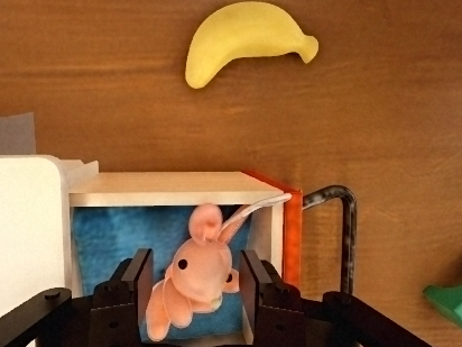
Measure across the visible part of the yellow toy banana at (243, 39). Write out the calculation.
Actual size: about 7.7 cm
Edges: (188, 52), (299, 27)
Size in pixels = sqrt((299 - 188)^2 + (52 - 27)^2) = 114 px
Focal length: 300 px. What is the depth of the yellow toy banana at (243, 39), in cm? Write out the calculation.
Depth = focal length * actual size / size in pixels = 300 * 7.7 / 114 = 20.3 cm
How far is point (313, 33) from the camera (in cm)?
22.8
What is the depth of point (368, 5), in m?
0.230
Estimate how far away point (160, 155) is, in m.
0.225
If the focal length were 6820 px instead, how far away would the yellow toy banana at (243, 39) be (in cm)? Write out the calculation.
Depth = focal length * actual size / size in pixels = 6820 * 7.7 / 114 = 460.6 cm
